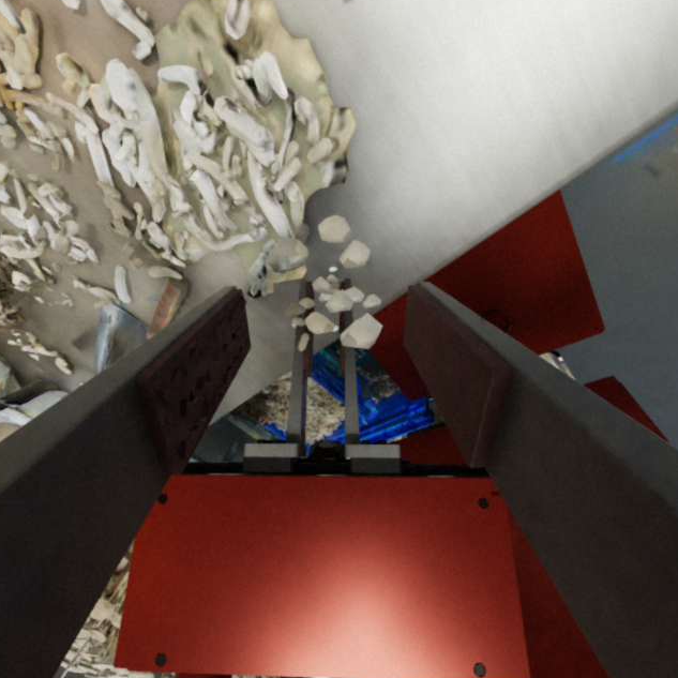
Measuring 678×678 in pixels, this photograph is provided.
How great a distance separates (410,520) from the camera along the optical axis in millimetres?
128

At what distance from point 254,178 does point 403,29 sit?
0.149m

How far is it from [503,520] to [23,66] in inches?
18.78

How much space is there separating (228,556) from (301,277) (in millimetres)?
277

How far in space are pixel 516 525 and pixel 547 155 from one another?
0.301 m

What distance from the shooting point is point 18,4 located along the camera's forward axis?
10.18 inches

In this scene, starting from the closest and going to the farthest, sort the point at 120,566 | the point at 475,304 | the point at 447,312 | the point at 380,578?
1. the point at 447,312
2. the point at 380,578
3. the point at 120,566
4. the point at 475,304

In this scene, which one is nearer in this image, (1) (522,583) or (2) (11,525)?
(2) (11,525)

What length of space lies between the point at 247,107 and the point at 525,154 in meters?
0.228

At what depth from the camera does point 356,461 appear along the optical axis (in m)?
0.139

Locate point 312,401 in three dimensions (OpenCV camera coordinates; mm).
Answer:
(-111, 259, 1203)

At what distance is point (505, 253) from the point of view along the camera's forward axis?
749 mm

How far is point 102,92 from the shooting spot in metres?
0.249

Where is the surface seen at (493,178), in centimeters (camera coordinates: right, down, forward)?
(12.9, -13.2, 27.4)

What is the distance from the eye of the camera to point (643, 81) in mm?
231

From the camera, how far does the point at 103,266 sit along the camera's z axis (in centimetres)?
38.4

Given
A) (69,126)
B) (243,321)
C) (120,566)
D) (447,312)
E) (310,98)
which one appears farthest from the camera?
(120,566)

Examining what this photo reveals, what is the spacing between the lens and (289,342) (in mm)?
406

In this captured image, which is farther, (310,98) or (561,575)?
(310,98)

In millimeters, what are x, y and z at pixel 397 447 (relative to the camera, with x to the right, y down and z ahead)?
(27, 52, 141)

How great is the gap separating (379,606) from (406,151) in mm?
309

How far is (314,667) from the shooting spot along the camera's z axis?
109 mm
